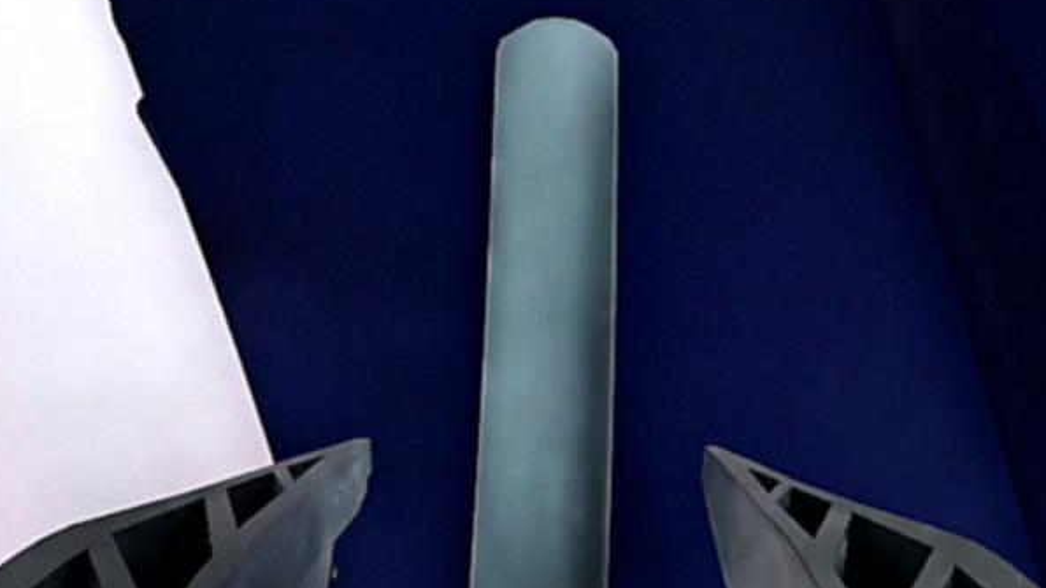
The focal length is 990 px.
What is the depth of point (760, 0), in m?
0.16
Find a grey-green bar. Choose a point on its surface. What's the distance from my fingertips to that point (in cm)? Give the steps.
Where the fingertips would meet: at (537, 460), depth: about 11.8 cm
Grey-green bar: at (567, 218), depth: about 13.2 cm
Forward = object depth - fingertip depth = 13.2 - 11.8 = 1.4 cm
Right of the fingertips: about 0.3 cm
Down from the fingertips: about -3.0 cm
Distance = sqrt(forward^2 + right^2 + down^2) = sqrt(1.4^2 + 0.3^2 + (-3.0)^2) = 3.3 cm
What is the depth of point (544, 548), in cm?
12.2
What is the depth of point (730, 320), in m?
0.15
